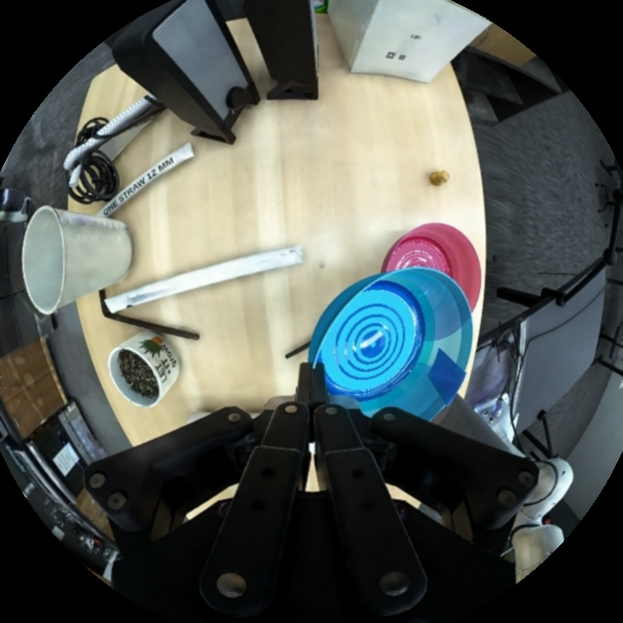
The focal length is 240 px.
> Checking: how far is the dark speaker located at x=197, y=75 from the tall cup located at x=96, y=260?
about 182 mm
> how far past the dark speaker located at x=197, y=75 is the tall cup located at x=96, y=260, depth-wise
about 60 mm
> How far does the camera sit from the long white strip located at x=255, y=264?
about 223 mm
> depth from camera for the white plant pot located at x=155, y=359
about 211 mm
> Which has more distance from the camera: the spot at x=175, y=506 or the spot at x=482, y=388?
the spot at x=482, y=388
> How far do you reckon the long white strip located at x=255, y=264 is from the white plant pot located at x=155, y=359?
about 150 mm
